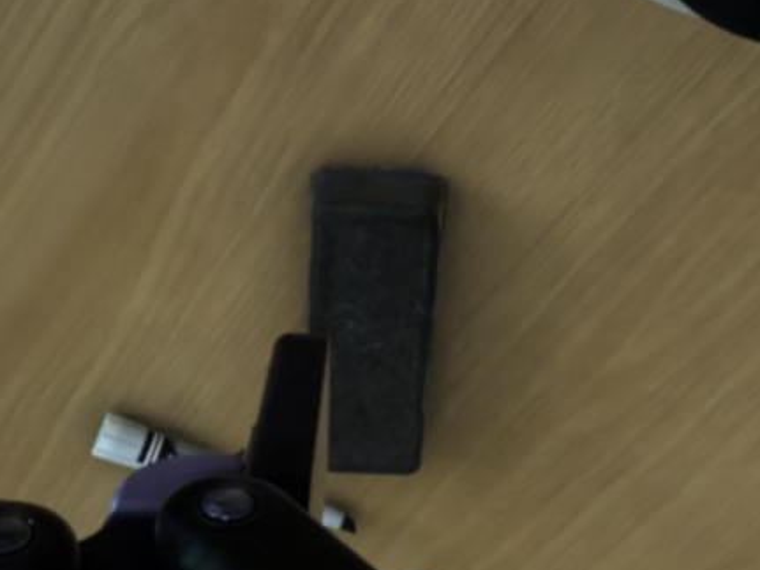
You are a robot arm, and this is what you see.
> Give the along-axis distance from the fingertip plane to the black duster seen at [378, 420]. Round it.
32 cm or so.
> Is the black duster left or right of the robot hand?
Left, as far as I can tell.
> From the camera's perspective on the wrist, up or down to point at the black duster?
It has to go down to point at the black duster.
